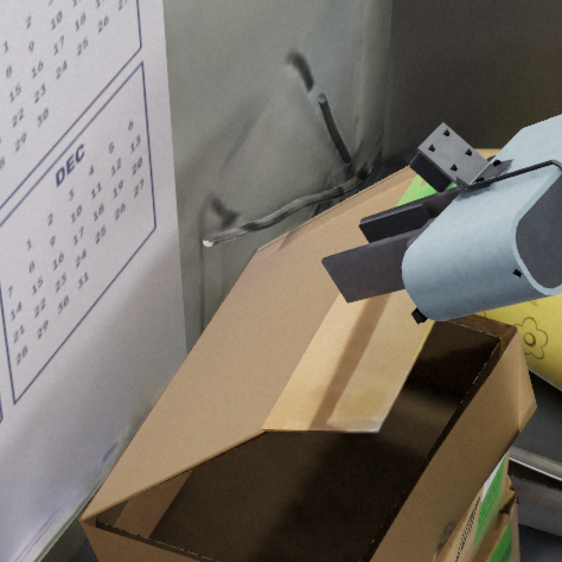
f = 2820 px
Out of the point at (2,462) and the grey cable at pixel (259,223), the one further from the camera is the grey cable at pixel (259,223).
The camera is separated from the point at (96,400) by 1.86 m.
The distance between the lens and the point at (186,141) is 2.02 m.
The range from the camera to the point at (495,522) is 1.99 m.
